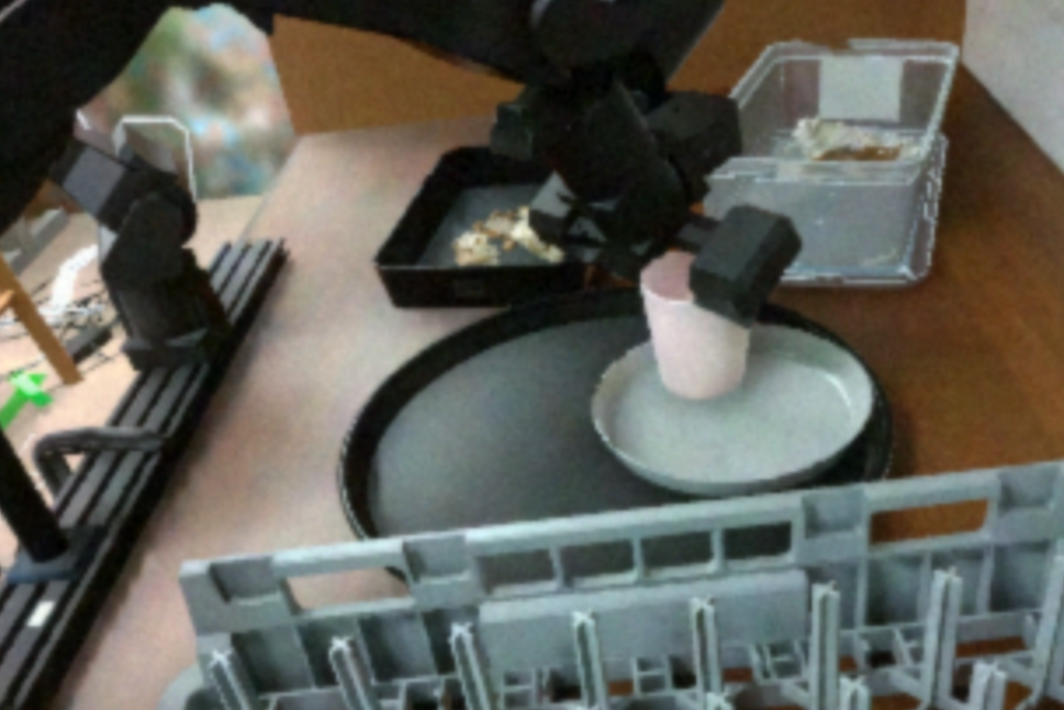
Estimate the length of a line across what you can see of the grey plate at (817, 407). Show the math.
Real size ≈ 18.2 cm
Edge pixels: (602, 435), (871, 388)
Apparent size = √((871 - 602)² + (435 - 388)²) = 273 px
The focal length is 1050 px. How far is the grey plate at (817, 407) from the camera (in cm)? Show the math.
Distance from the camera = focal length × real size / apparent size = 1050 × 18.2 / 273 = 70.0 cm
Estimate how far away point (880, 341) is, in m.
0.780
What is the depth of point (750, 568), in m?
0.509
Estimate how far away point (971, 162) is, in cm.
102.0
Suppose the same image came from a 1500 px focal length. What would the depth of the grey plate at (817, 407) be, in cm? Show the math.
Distance from the camera = focal length × real size / apparent size = 1500 × 18.2 / 273 = 100.0 cm
